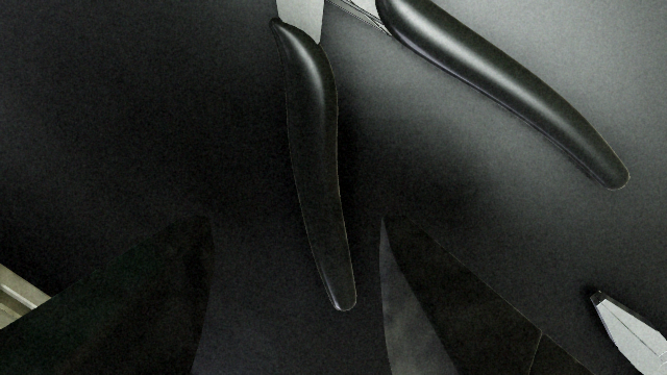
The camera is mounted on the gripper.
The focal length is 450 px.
In a straight line, how far is the wire cutters at (511, 82) from the fingertips? Estimated at 2.8 inches.
In a straight line, how far is point (207, 68) from the fingertips? Estimated at 2.6 inches.
In a straight line, how far is the pliers from the fingertips? Estimated at 5.4 inches.
